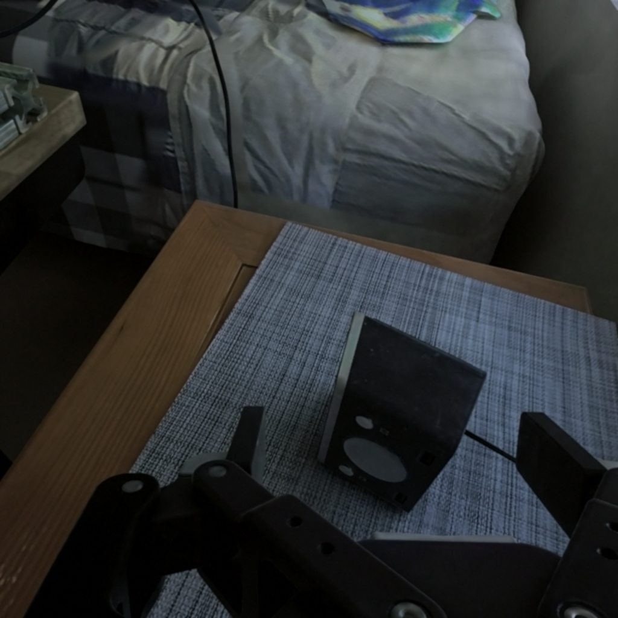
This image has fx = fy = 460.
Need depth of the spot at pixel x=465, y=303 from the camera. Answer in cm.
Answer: 43.1 centimeters
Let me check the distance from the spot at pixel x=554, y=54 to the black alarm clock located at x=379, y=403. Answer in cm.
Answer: 116.2 centimeters
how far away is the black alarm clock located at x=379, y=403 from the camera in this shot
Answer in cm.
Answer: 24.0 centimeters
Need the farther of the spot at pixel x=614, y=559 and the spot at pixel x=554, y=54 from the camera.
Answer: the spot at pixel x=554, y=54
